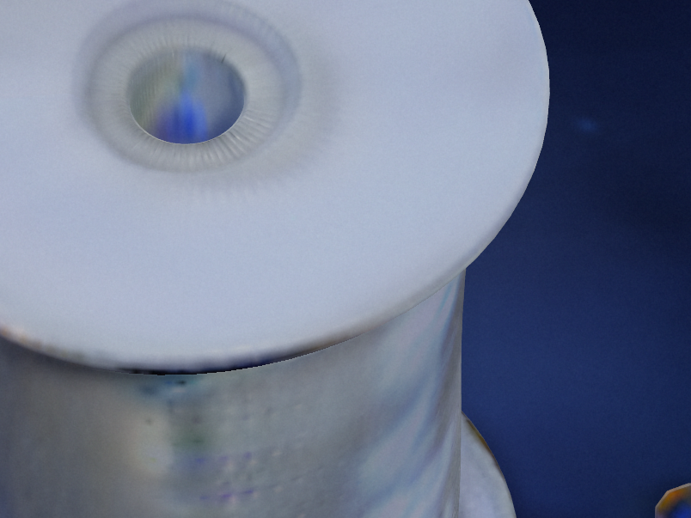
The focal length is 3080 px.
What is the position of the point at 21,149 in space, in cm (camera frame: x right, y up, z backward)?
(-4.3, 1.4, -40.7)

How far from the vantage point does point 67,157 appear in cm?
40.6

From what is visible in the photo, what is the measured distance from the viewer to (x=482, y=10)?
1.381ft

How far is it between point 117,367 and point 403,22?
69 millimetres

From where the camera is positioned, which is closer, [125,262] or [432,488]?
[125,262]

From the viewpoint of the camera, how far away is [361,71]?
41.5 centimetres

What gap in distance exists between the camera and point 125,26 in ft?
1.382

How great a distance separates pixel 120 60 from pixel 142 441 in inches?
2.05

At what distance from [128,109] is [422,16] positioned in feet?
0.138

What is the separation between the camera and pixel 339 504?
43.7cm

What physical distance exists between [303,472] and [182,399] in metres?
0.029

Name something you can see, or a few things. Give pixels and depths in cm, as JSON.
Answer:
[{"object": "small teardrop-shaped scrap", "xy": [690, 503], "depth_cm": 51.2}]

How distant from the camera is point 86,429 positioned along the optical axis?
41.4cm

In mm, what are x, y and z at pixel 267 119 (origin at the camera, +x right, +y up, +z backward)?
(-10, 19, -413)

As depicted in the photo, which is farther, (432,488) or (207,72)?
(432,488)

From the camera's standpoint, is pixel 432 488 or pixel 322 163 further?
pixel 432 488

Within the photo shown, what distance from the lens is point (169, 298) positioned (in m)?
0.390

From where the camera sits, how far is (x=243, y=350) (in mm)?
384
